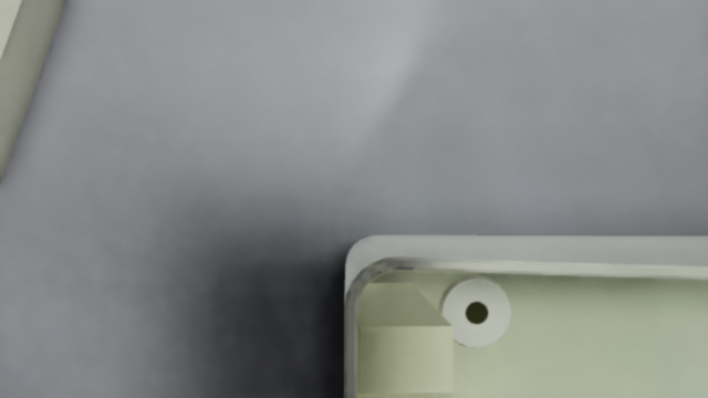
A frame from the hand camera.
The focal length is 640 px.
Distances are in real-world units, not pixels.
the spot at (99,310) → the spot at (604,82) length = 123 millimetres.
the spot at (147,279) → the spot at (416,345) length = 74 millimetres.
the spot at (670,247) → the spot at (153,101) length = 107 millimetres.
